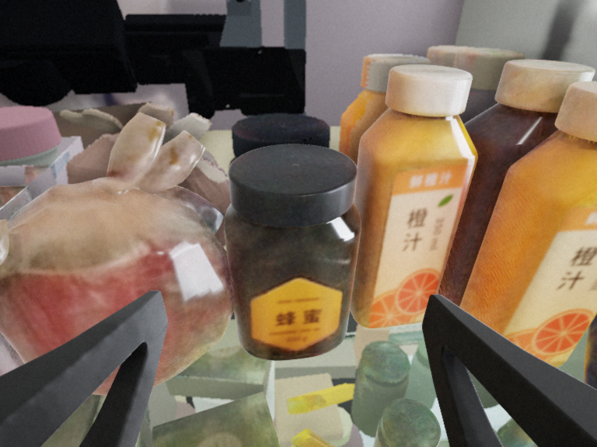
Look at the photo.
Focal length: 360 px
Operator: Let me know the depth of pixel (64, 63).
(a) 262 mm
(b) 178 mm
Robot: (b)
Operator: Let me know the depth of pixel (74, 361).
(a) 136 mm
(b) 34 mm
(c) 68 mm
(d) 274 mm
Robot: (c)
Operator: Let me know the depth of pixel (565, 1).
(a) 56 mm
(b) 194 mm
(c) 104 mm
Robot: (b)
